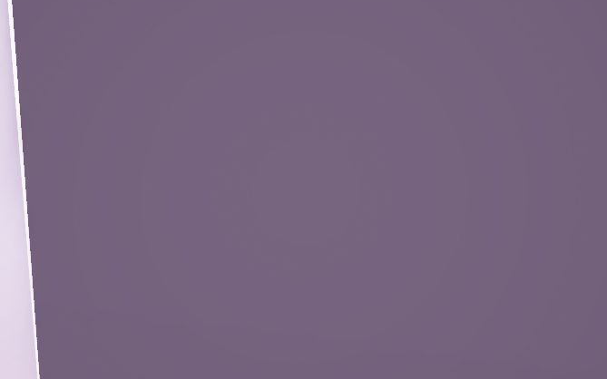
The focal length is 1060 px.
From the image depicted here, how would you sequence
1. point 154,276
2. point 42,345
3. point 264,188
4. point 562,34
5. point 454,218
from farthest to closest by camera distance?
point 42,345 > point 154,276 > point 264,188 > point 454,218 > point 562,34

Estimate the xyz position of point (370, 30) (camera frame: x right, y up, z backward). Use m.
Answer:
(0.034, 0.080, -0.531)

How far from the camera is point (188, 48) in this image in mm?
572

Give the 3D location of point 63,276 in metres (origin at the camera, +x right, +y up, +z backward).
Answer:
(-0.144, -0.053, -0.634)

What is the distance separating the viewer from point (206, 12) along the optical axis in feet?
1.848

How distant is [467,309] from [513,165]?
8.0 cm

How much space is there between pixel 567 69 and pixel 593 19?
0.026 meters

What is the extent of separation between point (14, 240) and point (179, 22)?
8.86 inches

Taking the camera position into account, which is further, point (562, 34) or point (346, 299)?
point (346, 299)

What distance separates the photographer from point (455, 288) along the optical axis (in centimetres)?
54.3

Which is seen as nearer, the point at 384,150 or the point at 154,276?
the point at 384,150

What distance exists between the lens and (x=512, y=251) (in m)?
0.528

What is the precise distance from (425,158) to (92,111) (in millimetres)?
196

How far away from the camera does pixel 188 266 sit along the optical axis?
0.600m

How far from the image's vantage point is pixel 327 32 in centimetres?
54.0

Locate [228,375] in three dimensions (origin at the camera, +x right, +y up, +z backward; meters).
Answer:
(-0.043, -0.107, -0.605)

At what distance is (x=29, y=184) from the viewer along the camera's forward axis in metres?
0.630

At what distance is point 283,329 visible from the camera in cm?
58.6

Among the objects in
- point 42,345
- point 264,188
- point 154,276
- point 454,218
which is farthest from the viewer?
point 42,345

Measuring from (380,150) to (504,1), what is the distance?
0.098m

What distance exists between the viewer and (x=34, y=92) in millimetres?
615

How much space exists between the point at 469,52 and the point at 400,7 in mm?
41

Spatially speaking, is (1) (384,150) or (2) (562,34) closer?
(2) (562,34)
